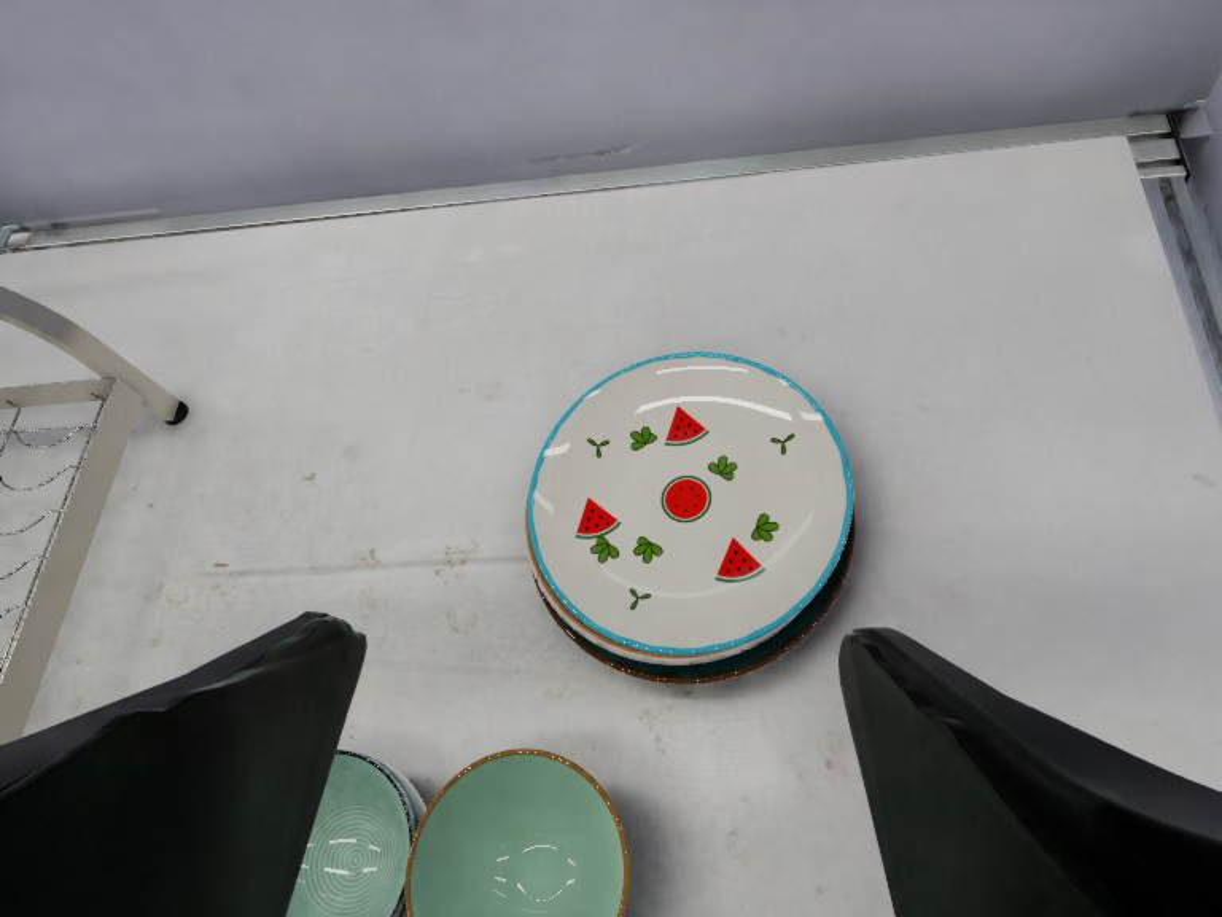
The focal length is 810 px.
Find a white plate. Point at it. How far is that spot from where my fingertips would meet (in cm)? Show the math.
Where the fingertips would meet: at (601, 614), depth ≈ 14.3 cm
White plate: at (710, 538), depth ≈ 51.2 cm
Forward = object depth - fingertip depth = 51.2 - 14.3 = 36.9 cm
Right of the fingertips ≈ 6.5 cm
Down from the fingertips ≈ 2.3 cm
Distance = √(forward² + right² + down²) = √(36.9² + 6.5² + 2.3²) = 37.5 cm
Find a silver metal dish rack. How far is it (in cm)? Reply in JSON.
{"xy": [104, 360], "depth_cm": 62.6}
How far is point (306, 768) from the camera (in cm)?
12.9
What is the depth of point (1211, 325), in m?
0.581
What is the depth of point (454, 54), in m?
0.669
